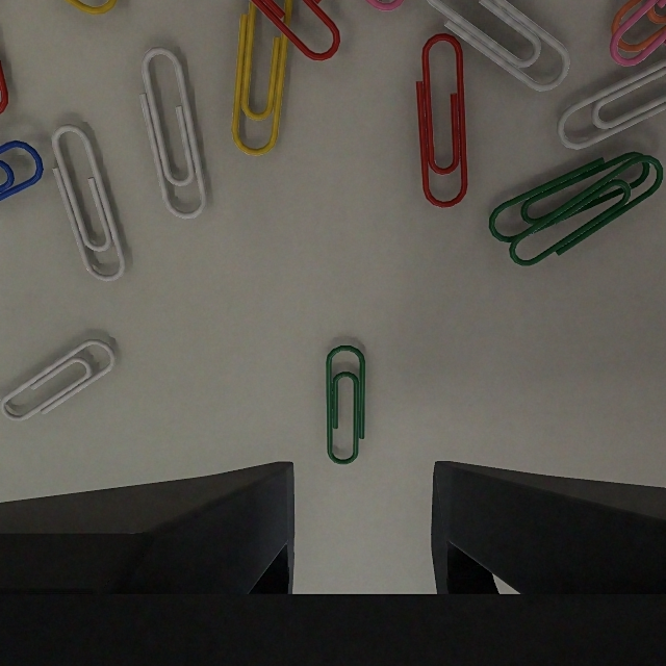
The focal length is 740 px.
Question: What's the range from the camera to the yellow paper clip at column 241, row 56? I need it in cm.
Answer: 11.2 centimeters

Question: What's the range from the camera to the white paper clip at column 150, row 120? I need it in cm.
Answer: 11.7 centimeters

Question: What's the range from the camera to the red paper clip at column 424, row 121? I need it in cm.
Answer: 11.7 centimeters

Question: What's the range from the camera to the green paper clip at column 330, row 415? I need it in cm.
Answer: 14.3 centimeters

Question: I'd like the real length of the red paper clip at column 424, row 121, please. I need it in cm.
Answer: 2.7 centimeters

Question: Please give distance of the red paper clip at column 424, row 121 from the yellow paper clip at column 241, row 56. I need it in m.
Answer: 0.030 meters

